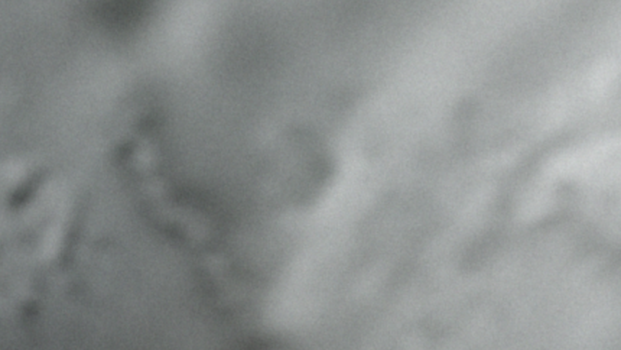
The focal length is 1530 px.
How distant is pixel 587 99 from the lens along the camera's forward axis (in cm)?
8.3

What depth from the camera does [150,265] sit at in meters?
0.089

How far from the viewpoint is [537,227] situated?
8.7cm

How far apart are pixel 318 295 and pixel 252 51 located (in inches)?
0.65

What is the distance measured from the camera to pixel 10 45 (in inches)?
3.19

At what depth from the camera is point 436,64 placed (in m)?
0.082

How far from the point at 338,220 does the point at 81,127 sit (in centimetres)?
1.5

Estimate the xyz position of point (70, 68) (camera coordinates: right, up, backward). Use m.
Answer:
(-0.013, 0.006, -0.082)

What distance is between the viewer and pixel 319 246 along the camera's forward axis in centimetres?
8.8

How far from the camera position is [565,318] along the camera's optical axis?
0.091 m

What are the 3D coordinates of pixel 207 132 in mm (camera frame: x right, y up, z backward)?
(-6, 2, -84)

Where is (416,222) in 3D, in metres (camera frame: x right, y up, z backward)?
(0.006, -0.003, -0.087)

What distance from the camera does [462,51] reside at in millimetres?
81

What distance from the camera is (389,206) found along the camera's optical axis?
0.086 meters
